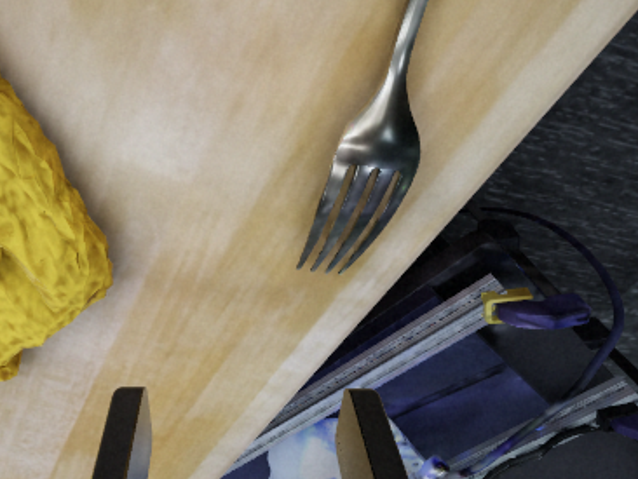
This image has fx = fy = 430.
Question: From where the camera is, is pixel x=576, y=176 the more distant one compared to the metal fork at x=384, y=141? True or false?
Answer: True

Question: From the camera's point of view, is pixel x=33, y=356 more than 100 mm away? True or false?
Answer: True

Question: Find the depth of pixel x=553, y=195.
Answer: Pixel x=553, y=195 sits about 144.9 cm away.

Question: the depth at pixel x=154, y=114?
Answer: Estimated at 13.2 cm.

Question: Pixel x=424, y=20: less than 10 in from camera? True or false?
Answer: True

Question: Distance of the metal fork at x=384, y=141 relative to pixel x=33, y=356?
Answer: Estimated: 17.7 cm.

